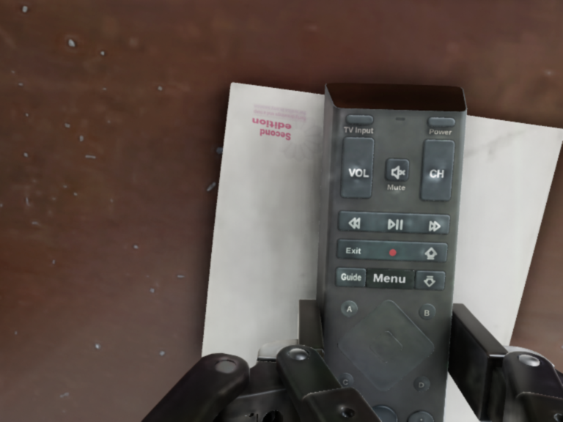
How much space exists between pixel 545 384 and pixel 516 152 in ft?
0.298

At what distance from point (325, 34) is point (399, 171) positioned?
6.1 centimetres

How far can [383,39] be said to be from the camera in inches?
6.47

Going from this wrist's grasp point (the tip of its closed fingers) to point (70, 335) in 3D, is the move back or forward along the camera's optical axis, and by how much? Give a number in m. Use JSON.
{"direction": "forward", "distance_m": 0.026}

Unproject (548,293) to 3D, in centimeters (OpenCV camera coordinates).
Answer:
(11.1, 3.4, 18.4)

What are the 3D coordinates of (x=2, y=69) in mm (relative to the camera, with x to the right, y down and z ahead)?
(-105, -54, 168)

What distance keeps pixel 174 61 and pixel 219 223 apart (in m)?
0.063

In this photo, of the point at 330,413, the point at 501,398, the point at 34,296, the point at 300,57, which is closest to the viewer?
the point at 330,413

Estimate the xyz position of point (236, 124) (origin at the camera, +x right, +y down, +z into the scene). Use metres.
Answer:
(-0.017, -0.032, 0.164)

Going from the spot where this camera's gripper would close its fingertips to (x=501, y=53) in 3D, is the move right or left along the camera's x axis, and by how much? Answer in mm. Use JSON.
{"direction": "right", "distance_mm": 46}

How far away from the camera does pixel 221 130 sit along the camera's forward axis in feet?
0.564

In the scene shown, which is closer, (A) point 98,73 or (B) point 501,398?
(B) point 501,398

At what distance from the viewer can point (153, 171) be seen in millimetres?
175

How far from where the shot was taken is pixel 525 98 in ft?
0.552

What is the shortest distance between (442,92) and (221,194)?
8.6 centimetres

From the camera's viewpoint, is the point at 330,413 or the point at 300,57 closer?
the point at 330,413

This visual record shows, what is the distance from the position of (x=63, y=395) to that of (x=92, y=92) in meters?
0.132

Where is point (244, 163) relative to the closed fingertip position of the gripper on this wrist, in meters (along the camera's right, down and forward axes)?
(-0.049, -0.059, 0.002)

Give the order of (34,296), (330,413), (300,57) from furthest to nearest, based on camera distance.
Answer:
(34,296) → (300,57) → (330,413)

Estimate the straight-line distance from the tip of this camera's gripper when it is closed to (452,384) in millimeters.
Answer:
50

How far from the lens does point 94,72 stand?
168mm

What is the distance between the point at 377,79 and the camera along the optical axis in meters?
0.167

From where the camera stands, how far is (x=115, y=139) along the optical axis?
0.173 m

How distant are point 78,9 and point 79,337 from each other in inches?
5.17

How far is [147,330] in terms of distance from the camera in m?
0.190

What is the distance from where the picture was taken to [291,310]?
6.99 inches

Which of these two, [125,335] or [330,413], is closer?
[330,413]
